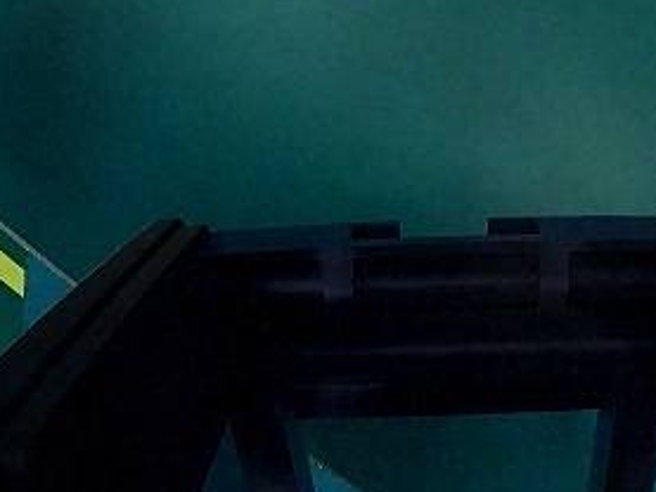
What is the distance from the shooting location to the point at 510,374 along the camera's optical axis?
6.9cm

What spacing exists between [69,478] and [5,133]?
0.324 ft

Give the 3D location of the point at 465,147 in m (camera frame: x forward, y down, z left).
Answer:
(0.109, -0.017, -0.023)

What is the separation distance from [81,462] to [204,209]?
0.08 m

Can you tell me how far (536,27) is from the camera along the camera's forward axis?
0.330 ft

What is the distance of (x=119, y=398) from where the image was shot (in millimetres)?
49

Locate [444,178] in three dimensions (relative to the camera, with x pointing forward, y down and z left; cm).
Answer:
(11.2, -1.2, -2.0)

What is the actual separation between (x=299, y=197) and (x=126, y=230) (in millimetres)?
34

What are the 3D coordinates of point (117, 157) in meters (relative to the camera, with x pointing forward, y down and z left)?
(0.119, -0.017, 0.039)

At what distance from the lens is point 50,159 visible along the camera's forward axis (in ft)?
0.40

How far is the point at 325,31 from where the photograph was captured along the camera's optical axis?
0.348ft

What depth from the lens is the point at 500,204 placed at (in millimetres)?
112

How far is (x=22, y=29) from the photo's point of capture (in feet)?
0.37

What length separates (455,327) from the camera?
6.9 centimetres

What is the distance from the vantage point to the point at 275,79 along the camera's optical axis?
0.11 m

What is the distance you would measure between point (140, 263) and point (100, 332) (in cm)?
1.3
